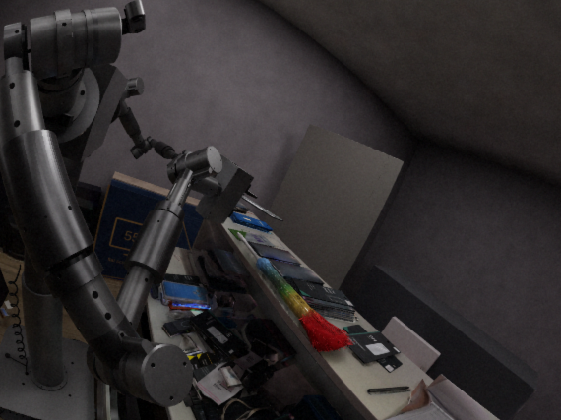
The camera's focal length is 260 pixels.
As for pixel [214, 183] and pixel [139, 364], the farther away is pixel [214, 183].
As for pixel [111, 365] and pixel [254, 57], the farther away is pixel [254, 57].
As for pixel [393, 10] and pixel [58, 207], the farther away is pixel [393, 10].
